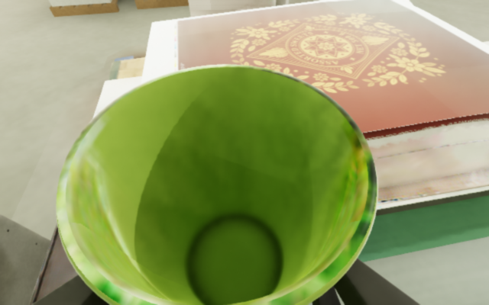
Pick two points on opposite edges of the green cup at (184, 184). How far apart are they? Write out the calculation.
Real span ≈ 6.7 cm
Opposite edges: (58, 184), (378, 184)
Span in the image = 378 − 58 = 320 px
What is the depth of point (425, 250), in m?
0.318
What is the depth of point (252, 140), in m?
0.099
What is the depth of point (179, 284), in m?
0.104
